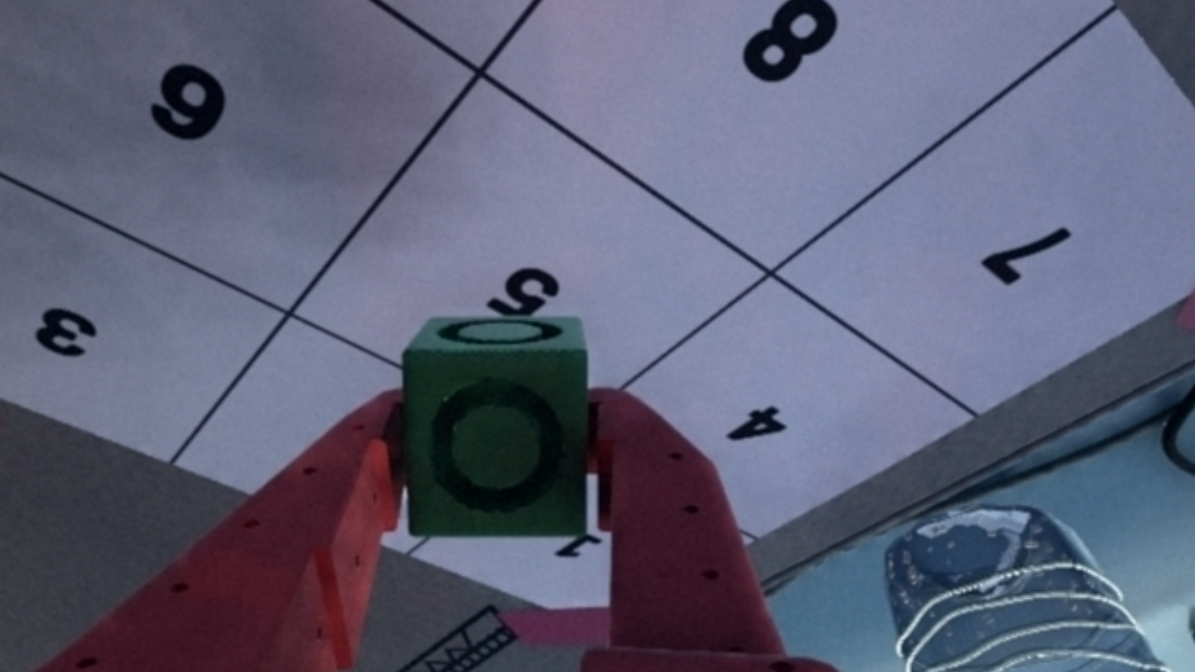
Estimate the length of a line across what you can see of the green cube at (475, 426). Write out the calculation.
Real size ~ 2.2 cm
Edge pixels: (404, 426), (587, 426)
Size in pixels = 587 - 404 = 183 px
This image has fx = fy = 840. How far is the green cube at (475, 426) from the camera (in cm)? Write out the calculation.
Depth = focal length * real size / size in pixels = 840 * 2.2 / 183 = 10.1 cm
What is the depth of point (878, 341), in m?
0.15
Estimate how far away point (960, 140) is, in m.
0.12
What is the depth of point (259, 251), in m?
0.14
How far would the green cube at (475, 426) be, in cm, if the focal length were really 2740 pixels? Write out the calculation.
Depth = focal length * real size / size in pixels = 2740 * 2.2 / 183 = 32.9 cm
